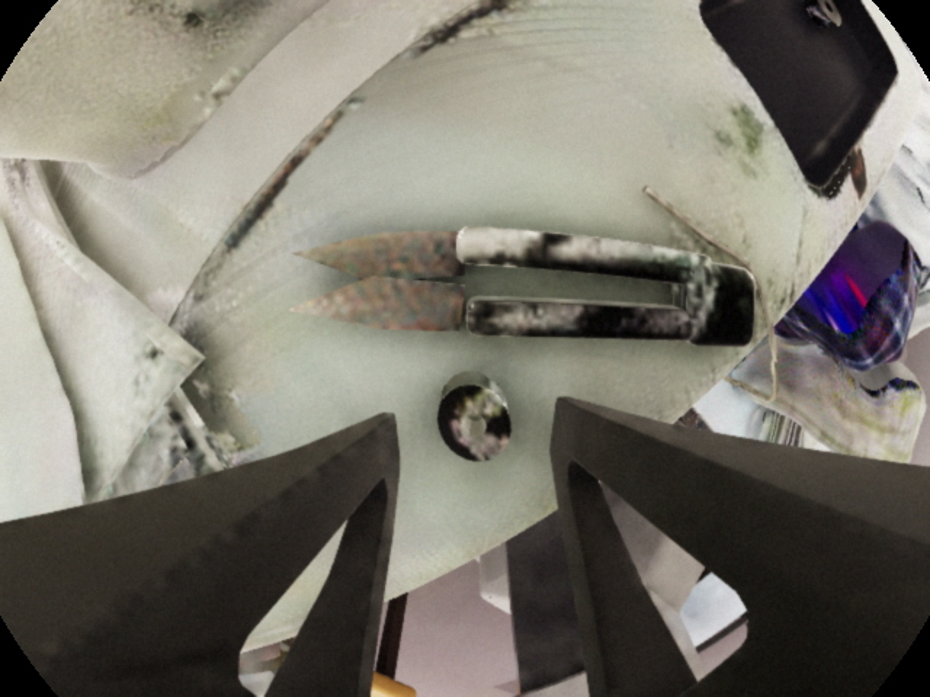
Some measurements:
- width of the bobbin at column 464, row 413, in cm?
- I'd put it at 1.5 centimeters.
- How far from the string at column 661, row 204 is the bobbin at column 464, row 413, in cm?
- 6.3 centimeters
